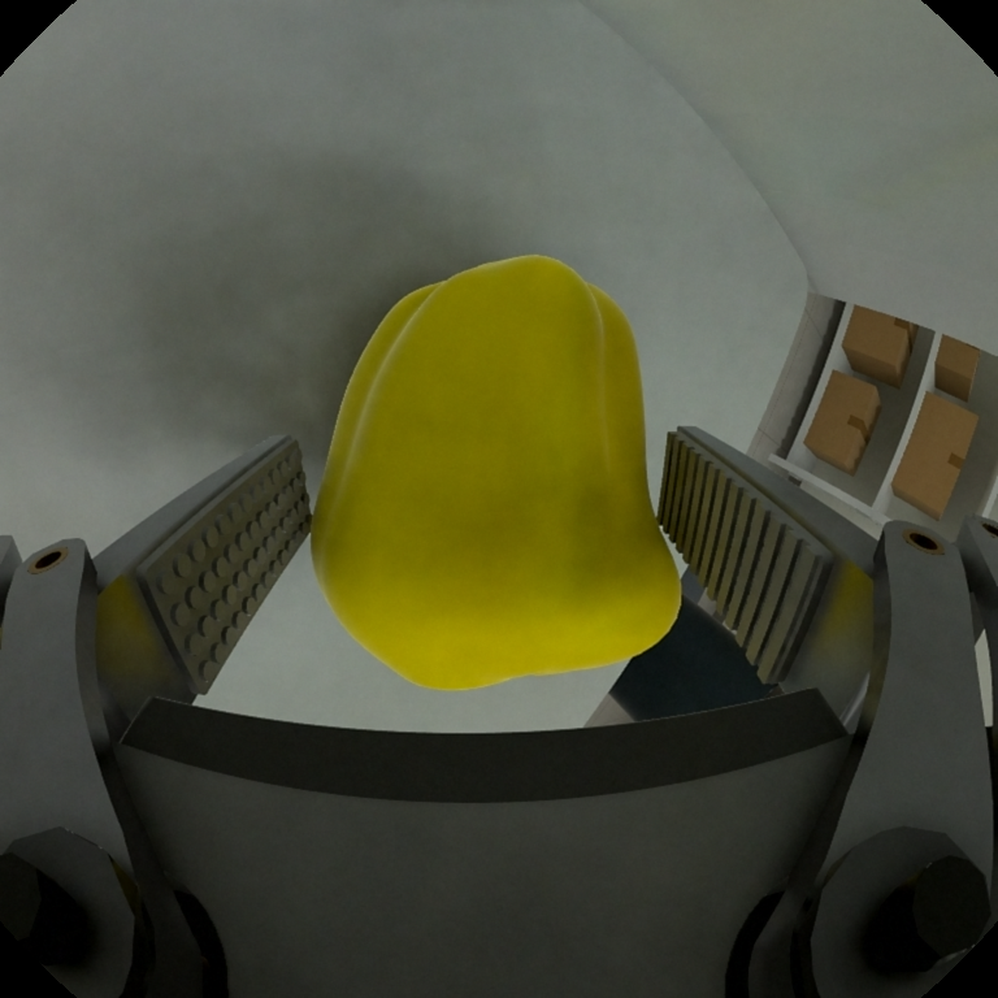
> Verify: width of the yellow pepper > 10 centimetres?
nope
